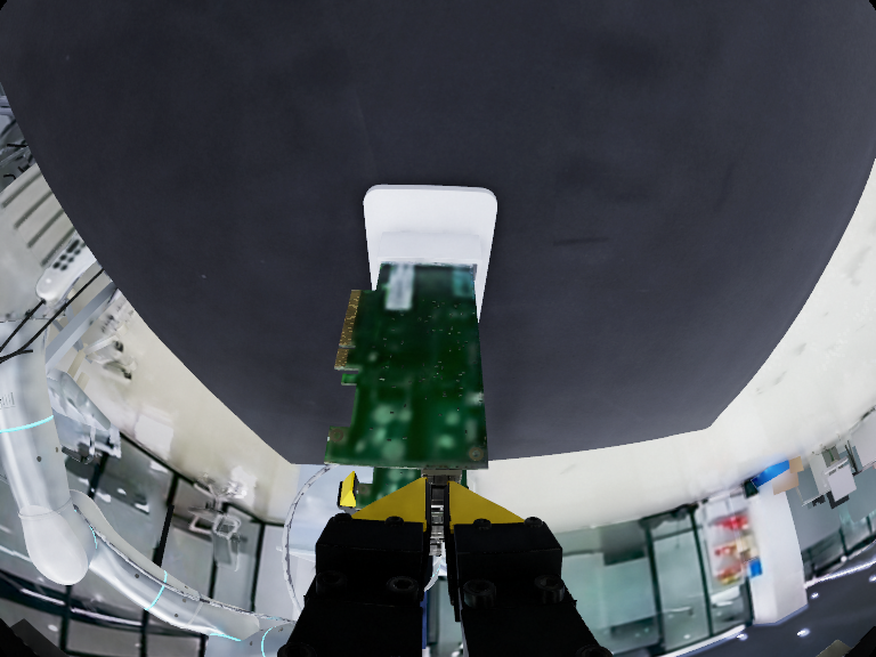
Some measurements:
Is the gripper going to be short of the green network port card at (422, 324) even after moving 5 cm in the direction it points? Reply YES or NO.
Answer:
YES
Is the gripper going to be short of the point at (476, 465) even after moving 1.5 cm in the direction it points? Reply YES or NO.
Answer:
YES
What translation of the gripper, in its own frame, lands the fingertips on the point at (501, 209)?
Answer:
You'd move 4.0 cm to the right, 13.6 cm up and 10.7 cm forward.
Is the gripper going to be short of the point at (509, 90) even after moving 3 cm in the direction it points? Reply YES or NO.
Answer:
YES
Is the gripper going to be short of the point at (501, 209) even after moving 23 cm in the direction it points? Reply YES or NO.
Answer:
NO
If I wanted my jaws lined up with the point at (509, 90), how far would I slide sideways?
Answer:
3.7 cm to the right, roughly.
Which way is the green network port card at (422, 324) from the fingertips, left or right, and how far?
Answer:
Probably 0.7 cm to the left.
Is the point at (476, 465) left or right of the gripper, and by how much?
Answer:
From here, 1.5 cm to the right.
